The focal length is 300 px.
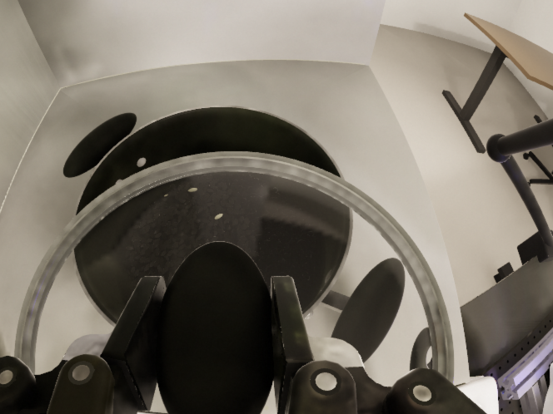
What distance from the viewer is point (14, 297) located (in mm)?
260

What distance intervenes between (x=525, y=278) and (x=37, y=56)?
109.8cm

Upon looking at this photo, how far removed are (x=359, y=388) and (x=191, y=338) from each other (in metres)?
0.047

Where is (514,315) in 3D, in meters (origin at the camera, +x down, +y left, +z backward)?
(0.202, -0.496, -0.455)

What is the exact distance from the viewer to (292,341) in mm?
62

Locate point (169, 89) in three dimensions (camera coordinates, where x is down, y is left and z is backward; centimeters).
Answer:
(-20.6, 17.7, -46.6)

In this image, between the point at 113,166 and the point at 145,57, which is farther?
the point at 145,57

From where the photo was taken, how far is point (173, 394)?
2.55 inches

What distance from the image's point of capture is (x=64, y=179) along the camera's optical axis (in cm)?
35.8

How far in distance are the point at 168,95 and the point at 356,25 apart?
0.353 m

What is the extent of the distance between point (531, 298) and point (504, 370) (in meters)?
0.193

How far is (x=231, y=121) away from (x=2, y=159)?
38.3 centimetres

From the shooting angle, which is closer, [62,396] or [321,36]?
[62,396]

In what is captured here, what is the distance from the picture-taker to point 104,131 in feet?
0.855

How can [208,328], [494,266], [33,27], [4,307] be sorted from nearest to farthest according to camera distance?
[208,328] < [4,307] < [33,27] < [494,266]

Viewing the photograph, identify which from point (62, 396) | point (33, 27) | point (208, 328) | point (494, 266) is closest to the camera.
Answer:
point (62, 396)

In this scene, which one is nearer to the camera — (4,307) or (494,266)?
(4,307)

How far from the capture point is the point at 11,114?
0.342 m

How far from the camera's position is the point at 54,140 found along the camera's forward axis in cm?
40.1

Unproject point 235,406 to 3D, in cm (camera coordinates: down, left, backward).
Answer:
(5.2, 1.0, -6.5)

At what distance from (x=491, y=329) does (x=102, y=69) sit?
0.901 metres

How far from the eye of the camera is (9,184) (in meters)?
0.347

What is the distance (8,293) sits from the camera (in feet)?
0.856
